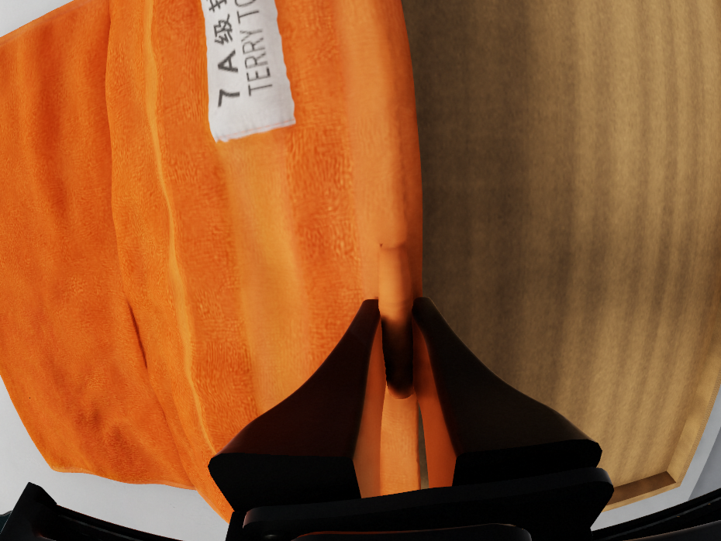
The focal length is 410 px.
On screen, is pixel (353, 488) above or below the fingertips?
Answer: Pixel (353, 488) appears below the fingertips in the picture.
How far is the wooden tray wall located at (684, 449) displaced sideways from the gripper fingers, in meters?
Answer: Roughly 0.239 meters right for the wooden tray wall located at (684, 449).
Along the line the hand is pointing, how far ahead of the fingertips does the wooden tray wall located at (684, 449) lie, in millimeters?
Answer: Close to 47 millimeters.
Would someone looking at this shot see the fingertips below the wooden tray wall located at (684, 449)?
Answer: No.
